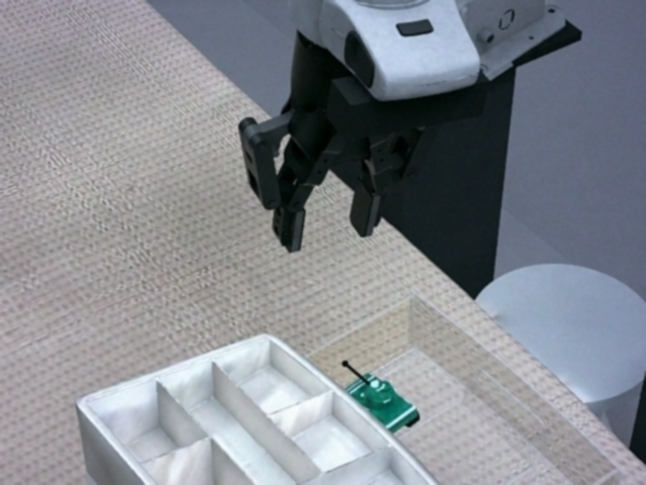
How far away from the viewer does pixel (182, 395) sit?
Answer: 0.97 m
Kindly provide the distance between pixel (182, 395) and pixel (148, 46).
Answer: 0.69 m
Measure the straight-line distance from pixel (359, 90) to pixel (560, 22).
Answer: 0.79 m
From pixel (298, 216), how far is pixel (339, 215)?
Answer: 0.42 m
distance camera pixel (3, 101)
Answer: 1.52 m
